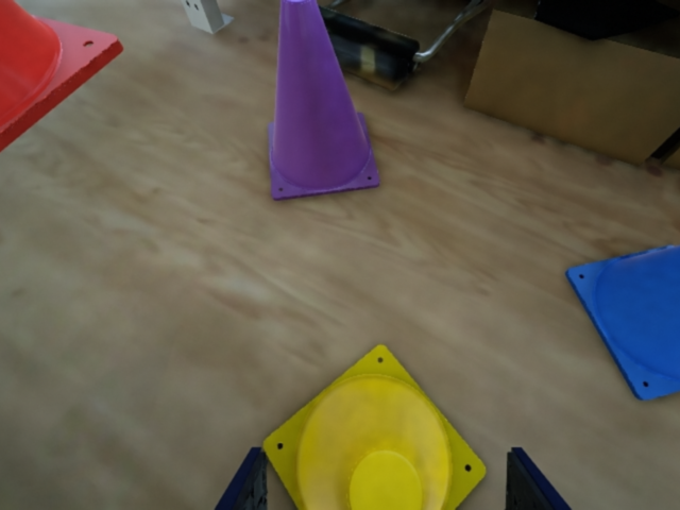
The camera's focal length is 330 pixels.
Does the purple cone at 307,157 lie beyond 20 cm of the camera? yes
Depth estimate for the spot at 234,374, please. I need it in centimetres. 30.2 cm
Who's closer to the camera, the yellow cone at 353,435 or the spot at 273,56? the yellow cone at 353,435
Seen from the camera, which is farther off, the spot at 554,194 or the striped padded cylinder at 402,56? the striped padded cylinder at 402,56
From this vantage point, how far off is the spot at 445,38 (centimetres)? 47.1 cm
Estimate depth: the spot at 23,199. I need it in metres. 0.414 m
